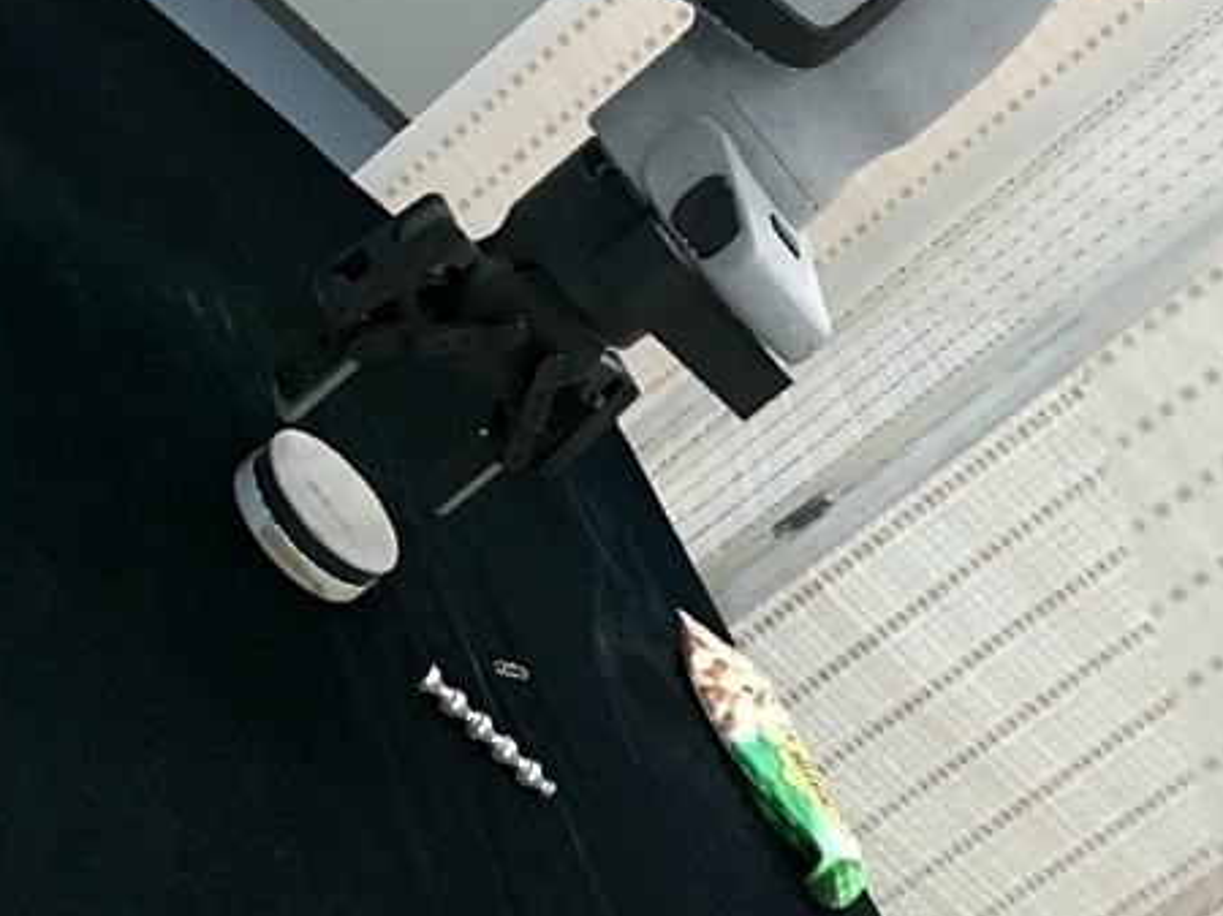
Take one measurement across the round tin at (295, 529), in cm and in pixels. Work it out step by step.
True size ≈ 7.1 cm
Edges: (241, 465), (352, 597)
Apparent size = √((352 − 241)² + (597 − 465)²) = 172 px
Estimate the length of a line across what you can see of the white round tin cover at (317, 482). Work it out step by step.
True size ≈ 7.3 cm
Edges: (277, 432), (388, 570)
Apparent size = √((388 − 277)² + (570 − 432)²) = 177 px
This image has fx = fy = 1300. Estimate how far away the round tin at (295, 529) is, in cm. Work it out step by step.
Distance = focal length × true size / apparent size = 1300 × 7.1 / 172 = 53.7 cm
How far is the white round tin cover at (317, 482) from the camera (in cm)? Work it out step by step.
Distance = focal length × true size / apparent size = 1300 × 7.3 / 177 = 53.6 cm
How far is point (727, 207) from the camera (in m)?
0.446
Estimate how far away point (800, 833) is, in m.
0.764
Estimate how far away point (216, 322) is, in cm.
62.6
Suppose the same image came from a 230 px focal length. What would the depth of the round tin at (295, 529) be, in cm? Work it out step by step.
Distance = focal length × true size / apparent size = 230 × 7.1 / 172 = 9.5 cm
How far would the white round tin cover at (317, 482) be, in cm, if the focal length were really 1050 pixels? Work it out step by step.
Distance = focal length × true size / apparent size = 1050 × 7.3 / 177 = 43.3 cm
